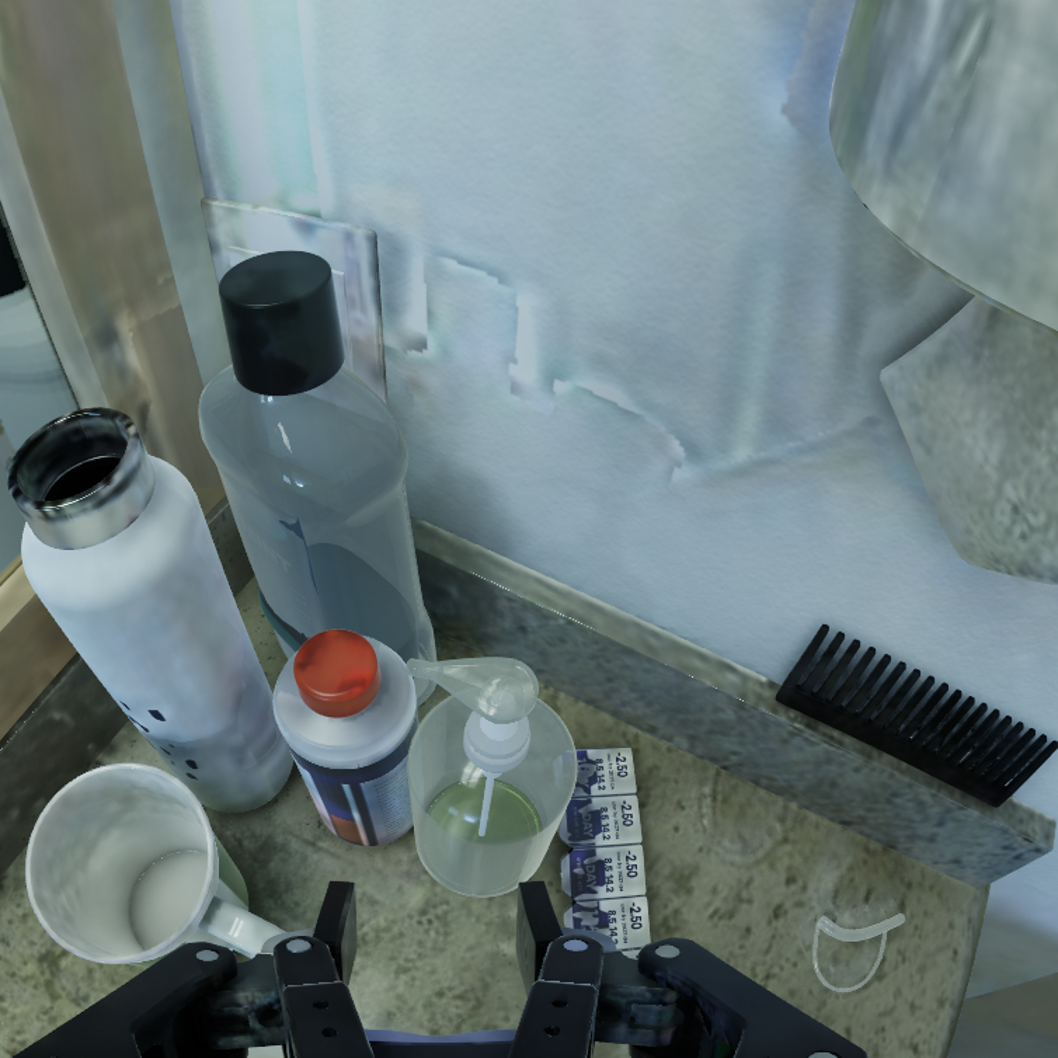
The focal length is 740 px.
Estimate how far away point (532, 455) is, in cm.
35.2
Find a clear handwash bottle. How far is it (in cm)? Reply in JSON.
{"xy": [476, 821], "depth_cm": 28.2}
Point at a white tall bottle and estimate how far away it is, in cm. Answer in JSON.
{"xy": [135, 567], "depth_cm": 23.5}
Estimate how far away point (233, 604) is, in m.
0.308
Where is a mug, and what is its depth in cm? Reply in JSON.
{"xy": [152, 842], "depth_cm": 36.6}
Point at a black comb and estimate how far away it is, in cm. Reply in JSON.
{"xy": [1002, 787], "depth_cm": 30.0}
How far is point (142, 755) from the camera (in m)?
0.428
